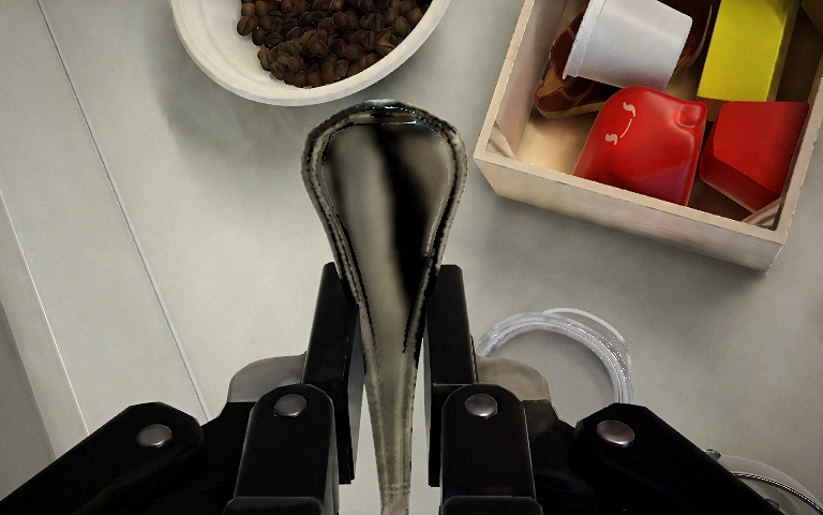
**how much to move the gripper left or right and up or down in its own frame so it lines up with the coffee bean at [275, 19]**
To line the gripper up with the coffee bean at [275, 19] in its own frame, it should move 0.069 m to the left and 0.050 m down.

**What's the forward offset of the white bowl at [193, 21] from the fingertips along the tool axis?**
That'd be 0.311 m.

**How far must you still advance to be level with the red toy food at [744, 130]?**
Around 0.213 m to go.

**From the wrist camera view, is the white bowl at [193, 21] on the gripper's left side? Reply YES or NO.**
YES

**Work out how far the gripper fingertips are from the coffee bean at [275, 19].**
Approximately 0.353 m.

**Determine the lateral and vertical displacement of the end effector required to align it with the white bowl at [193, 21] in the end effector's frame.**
The in-plane displacement from the gripper axis to the white bowl at [193, 21] amounts to 0.106 m to the left and 0.041 m down.

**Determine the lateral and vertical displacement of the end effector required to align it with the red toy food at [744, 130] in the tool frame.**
It's 0.144 m to the right and 0.057 m down in the gripper's frame.

